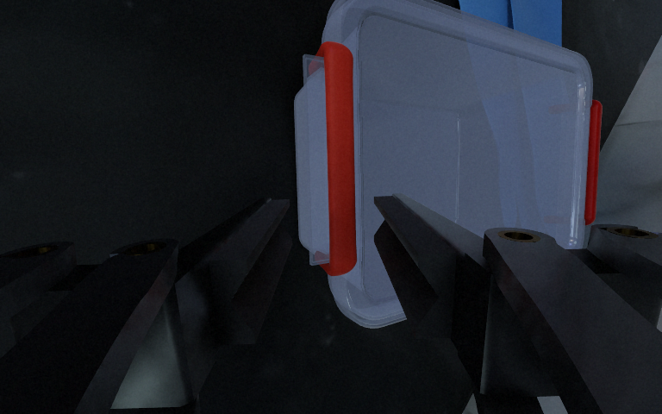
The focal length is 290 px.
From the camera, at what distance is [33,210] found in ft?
0.468

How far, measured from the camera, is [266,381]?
0.206m

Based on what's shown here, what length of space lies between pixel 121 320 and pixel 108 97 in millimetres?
173

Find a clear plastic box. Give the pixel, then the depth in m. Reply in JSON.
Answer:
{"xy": [340, 247], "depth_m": 0.109}

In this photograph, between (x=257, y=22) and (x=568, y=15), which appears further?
(x=568, y=15)

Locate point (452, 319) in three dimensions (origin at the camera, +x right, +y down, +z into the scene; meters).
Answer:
(0.025, 0.023, 0.060)

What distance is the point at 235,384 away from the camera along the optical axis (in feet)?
0.643

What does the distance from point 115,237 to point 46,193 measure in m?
0.036

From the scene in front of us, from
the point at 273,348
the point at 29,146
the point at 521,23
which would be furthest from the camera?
the point at 521,23

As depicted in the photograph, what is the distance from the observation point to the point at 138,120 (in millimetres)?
160

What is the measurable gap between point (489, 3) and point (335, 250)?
0.992 feet

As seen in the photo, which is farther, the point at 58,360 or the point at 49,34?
the point at 49,34

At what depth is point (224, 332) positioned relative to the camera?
0.061 m

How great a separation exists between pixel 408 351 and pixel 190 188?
0.233 metres

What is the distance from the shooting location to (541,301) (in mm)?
29

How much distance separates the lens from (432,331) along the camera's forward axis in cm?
6.1

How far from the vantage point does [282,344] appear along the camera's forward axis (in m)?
0.210

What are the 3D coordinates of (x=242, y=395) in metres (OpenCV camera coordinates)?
(-0.060, 0.129, 0.199)
